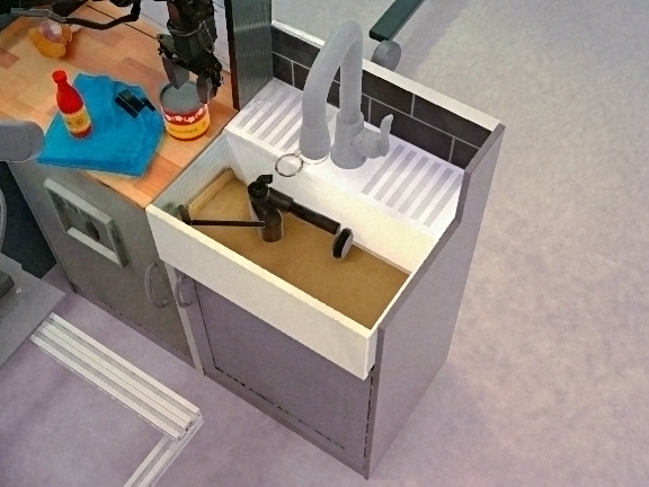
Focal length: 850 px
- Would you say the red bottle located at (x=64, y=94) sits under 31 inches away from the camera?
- No
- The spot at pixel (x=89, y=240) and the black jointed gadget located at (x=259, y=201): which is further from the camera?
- The spot at pixel (x=89, y=240)
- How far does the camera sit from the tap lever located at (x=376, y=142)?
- 42.0 inches
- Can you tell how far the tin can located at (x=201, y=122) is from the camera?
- 44.3 inches
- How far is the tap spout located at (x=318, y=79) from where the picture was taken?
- 34.5 inches
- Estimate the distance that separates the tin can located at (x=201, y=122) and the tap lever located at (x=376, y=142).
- 9.4 inches
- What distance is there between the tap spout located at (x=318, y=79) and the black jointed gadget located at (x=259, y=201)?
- 12.1 inches
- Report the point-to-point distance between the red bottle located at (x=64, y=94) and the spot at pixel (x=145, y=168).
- 5.4 inches
